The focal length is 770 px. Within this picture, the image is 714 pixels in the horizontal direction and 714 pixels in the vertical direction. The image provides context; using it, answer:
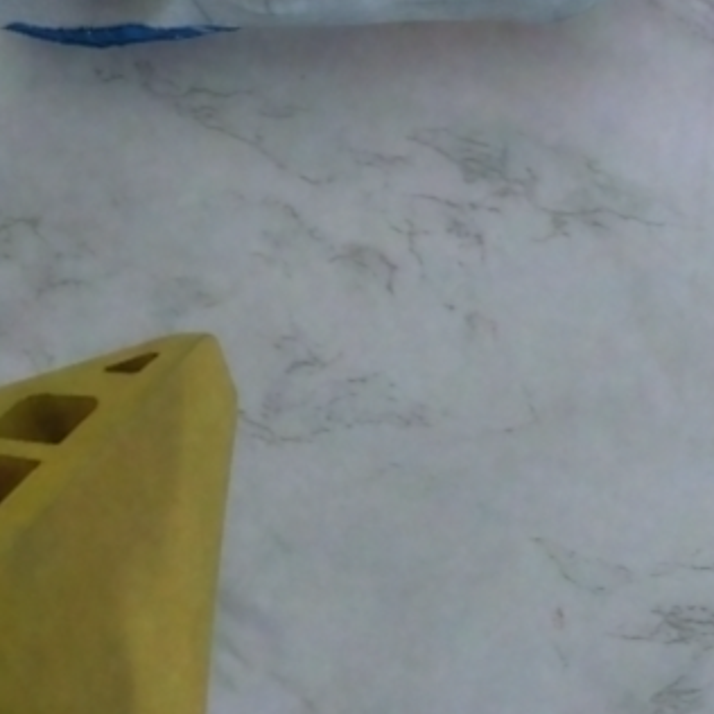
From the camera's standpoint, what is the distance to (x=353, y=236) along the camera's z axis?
272mm

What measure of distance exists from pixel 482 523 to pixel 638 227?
0.12 metres

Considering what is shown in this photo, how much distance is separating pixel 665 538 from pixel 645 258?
10.0 centimetres

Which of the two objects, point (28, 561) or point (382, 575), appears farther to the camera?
point (382, 575)

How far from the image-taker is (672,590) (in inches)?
9.33

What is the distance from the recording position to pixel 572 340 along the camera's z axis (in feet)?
0.84

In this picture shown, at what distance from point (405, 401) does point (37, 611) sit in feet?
0.67

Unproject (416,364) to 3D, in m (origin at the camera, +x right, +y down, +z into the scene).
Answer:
(0.020, 0.003, 0.261)

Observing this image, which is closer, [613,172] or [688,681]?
[688,681]

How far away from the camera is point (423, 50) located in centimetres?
28.4

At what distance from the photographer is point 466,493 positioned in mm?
251

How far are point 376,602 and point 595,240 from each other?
0.15 meters

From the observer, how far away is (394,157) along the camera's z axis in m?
0.28

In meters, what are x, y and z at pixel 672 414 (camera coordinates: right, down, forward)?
(0.107, 0.022, 0.248)

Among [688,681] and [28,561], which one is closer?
[28,561]

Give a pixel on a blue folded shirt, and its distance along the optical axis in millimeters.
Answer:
(93, 41), 261 millimeters

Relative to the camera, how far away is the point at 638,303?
0.26m

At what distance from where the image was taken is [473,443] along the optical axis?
25.4 cm
